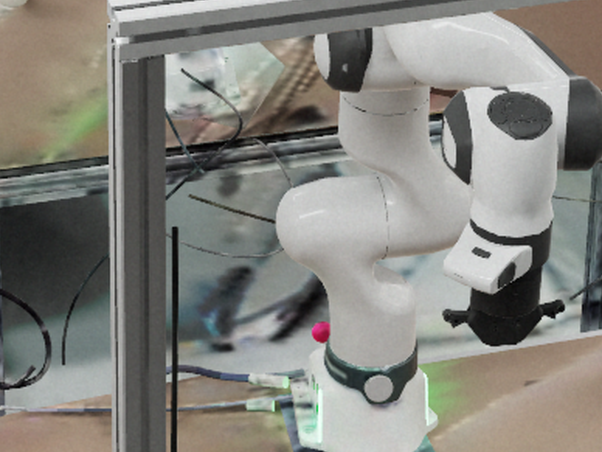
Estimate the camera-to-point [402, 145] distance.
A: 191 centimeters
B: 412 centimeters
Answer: B
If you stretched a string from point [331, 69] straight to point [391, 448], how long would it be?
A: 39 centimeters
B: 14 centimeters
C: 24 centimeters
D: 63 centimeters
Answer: D
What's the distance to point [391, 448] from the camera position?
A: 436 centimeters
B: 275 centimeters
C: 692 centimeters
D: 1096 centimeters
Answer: A
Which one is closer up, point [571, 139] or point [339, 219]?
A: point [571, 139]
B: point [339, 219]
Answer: A
